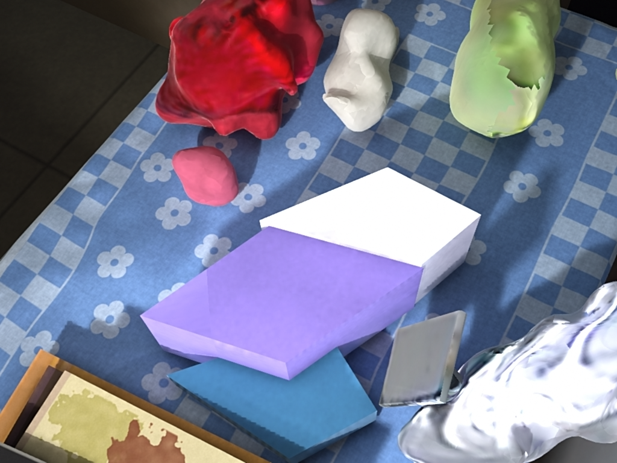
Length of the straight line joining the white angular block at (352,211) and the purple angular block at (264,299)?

The estimated distance from the purple angular block at (264,299) to the white angular block at (352,211) is 88mm.

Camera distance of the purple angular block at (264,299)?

From the viewpoint of this photo, the purple angular block at (264,299) is 453mm away.

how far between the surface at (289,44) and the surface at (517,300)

The distance of the surface at (289,44) from the surface at (517,300) is about 276mm.

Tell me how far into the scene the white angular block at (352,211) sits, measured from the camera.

The estimated depth of the white angular block at (352,211) from the camera is 479mm.

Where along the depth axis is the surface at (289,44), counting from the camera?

The camera sees the surface at (289,44) at a depth of 564mm.

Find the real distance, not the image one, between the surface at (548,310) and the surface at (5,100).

From the surface at (548,310) to the surface at (5,100) it is 1412mm.

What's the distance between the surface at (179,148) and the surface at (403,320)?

In the real scene, the surface at (179,148) and the surface at (403,320) are separated by 250mm, point to point.

